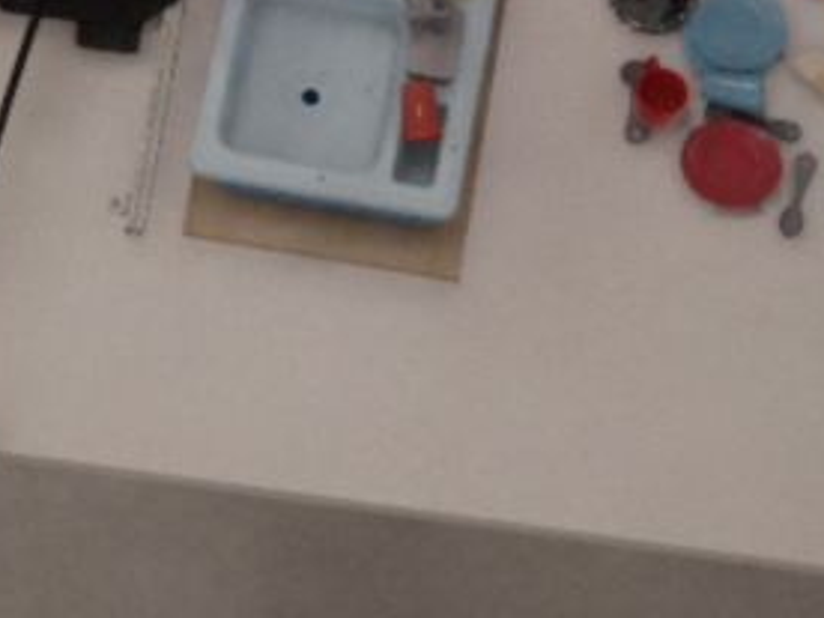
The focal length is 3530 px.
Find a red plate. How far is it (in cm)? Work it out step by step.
Location: (729, 180)
Edges: (687, 164), (782, 164)
Apparent span = 782 − 687 = 95 px
Actual span ≈ 9.7 cm
Depth = focal length × actual span / apparent span = 3530 × 9.7 / 95 = 360.4 cm
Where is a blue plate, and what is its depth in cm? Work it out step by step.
Location: (723, 13)
Edges: (698, 46), (780, 6)
Apparent span = √((780 − 698)² + (46 − 6)²) = 91 px
Actual span ≈ 9.8 cm
Depth = focal length × actual span / apparent span = 3530 × 9.8 / 91 = 380.2 cm
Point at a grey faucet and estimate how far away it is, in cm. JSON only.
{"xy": [431, 58], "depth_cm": 361.4}
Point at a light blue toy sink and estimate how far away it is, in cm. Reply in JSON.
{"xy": [329, 88], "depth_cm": 368.8}
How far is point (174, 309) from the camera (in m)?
3.613
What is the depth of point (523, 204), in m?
3.656
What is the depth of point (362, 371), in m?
3.573
